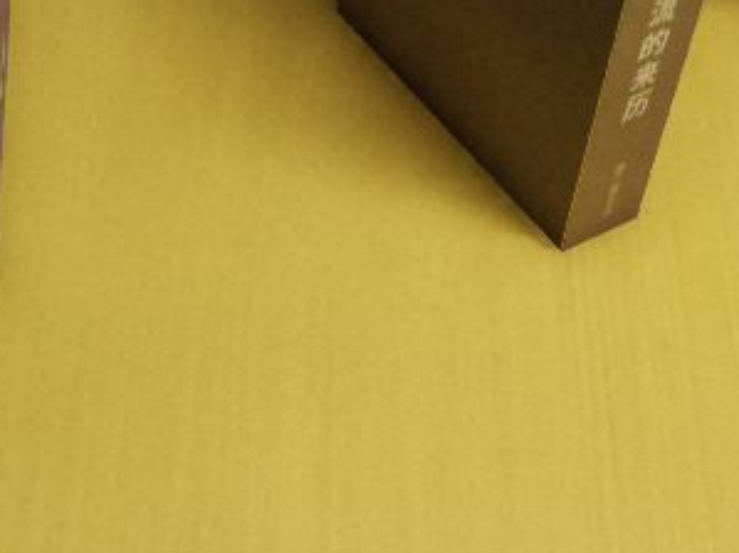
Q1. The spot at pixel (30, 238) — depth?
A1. 61.0 centimeters.

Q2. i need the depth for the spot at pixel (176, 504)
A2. 53.4 centimeters.

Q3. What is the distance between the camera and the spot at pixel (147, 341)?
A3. 58.0 centimeters.

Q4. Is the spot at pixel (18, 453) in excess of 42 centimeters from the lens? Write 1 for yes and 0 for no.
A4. 1

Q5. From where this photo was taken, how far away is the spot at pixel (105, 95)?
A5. 66.7 centimeters.

